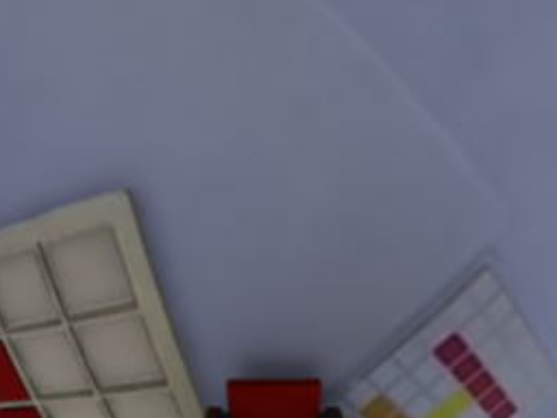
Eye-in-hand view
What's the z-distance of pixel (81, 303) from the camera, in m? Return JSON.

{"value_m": 0.121}

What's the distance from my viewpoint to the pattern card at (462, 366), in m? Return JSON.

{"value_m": 0.129}

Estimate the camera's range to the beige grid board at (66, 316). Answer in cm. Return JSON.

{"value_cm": 12.0}

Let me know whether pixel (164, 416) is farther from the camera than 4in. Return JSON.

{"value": true}

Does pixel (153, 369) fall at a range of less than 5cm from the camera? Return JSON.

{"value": false}

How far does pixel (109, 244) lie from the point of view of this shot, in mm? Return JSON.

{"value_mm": 118}

